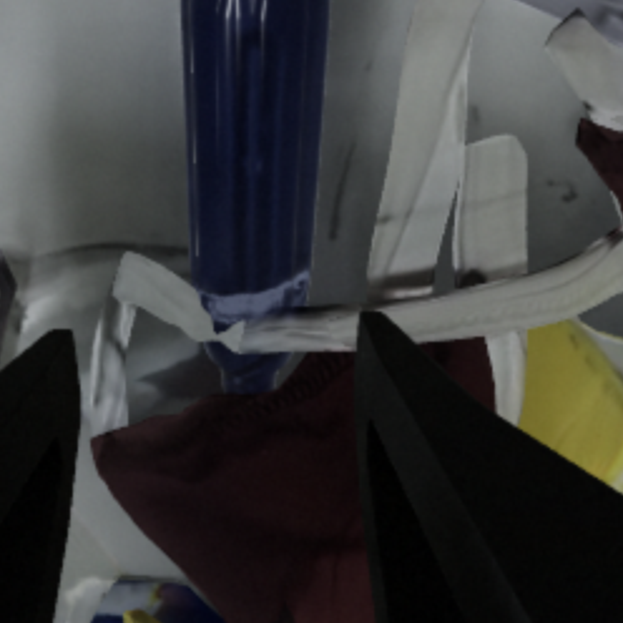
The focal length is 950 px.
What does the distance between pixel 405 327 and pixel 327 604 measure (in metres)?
0.062

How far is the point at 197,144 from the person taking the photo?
0.486ft

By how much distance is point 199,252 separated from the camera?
0.159 meters

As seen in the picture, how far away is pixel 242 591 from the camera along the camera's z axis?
196mm

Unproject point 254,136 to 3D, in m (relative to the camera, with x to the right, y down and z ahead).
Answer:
(-0.009, -0.027, 0.144)

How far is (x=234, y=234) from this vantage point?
0.154 m

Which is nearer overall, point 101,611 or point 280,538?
point 280,538

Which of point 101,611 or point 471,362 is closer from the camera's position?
point 471,362

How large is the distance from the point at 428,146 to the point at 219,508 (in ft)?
0.267

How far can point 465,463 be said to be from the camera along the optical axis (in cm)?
8.0

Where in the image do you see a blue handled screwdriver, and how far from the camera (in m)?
[242, 56], 0.138 m

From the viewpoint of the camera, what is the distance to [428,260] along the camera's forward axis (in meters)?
0.170

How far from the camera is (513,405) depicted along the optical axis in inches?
6.54

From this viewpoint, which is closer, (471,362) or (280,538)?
(471,362)

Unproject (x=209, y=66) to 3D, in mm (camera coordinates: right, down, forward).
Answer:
(-15, -37, 139)

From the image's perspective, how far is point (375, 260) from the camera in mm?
172

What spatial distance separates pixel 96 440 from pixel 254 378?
0.041m
